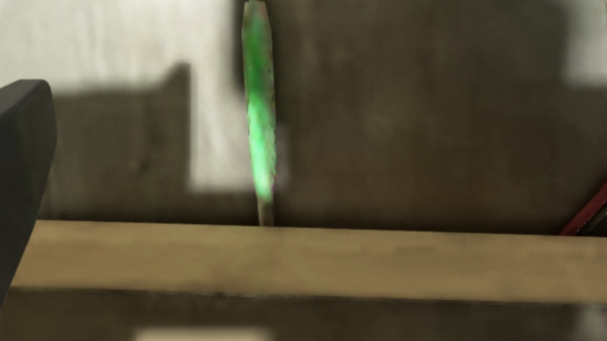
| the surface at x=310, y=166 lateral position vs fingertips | Left by 2 millimeters. |
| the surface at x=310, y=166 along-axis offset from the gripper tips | 83 millimeters. |
